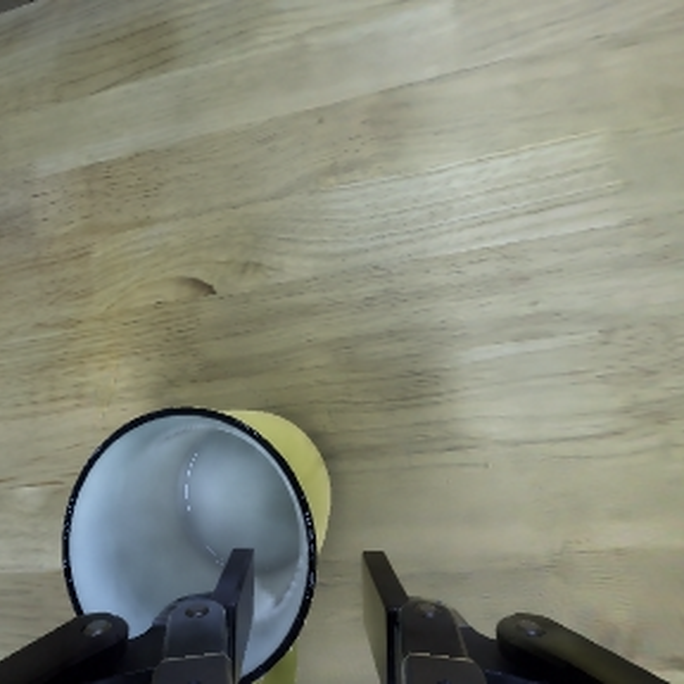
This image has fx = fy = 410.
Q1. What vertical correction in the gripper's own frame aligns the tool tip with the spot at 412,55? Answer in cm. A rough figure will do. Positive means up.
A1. 25

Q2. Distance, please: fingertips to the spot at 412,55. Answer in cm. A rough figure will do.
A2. 27

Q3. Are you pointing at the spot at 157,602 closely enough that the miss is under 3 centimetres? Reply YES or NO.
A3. NO

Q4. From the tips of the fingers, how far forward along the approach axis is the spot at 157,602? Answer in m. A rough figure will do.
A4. 0.04

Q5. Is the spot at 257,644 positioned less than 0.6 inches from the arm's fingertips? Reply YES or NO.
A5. NO

